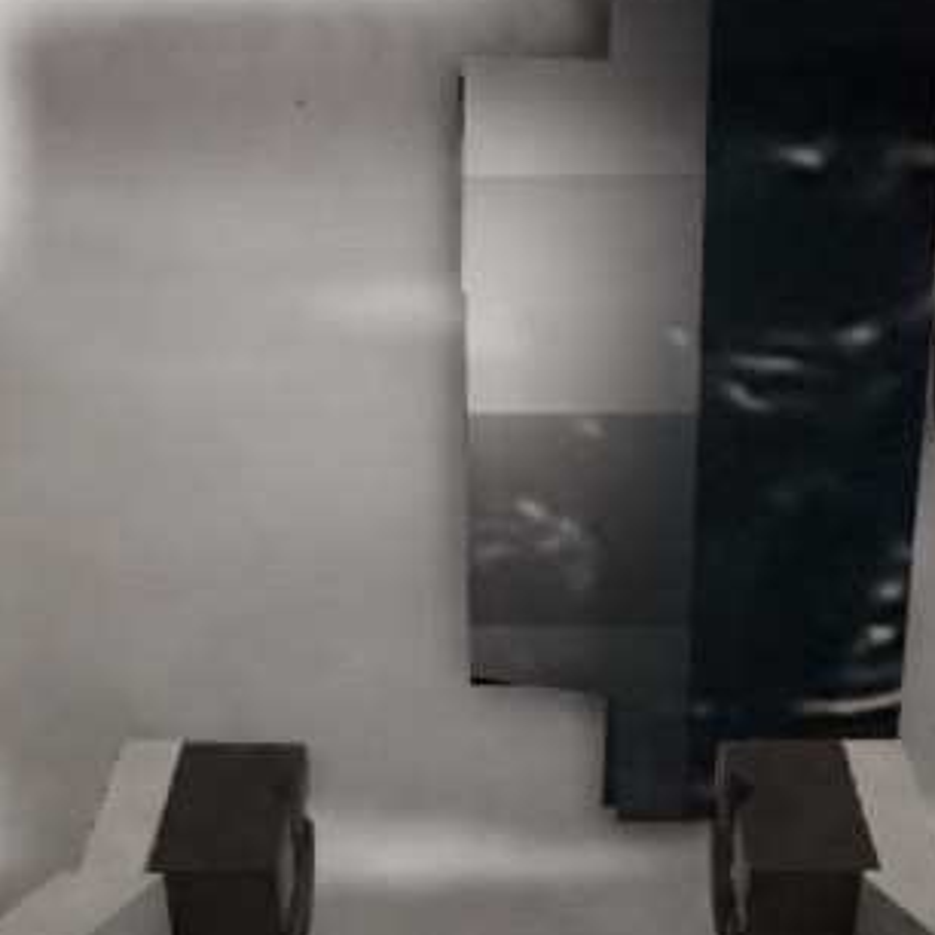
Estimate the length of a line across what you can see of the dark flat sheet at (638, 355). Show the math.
True size: about 7.6 cm
Opposite edges: (465, 341), (928, 379)
Size in pixels = sqrt((928 - 465)^2 + (379 - 341)^2) = 465 px
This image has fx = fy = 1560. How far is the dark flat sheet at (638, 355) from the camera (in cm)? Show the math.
Depth = focal length * true size / size in pixels = 1560 * 7.6 / 465 = 25.5 cm
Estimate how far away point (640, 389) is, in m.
0.25
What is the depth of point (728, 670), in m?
0.27
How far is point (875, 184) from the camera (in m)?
0.24
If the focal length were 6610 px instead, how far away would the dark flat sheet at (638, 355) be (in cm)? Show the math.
Depth = focal length * true size / size in pixels = 6610 * 7.6 / 465 = 108.0 cm
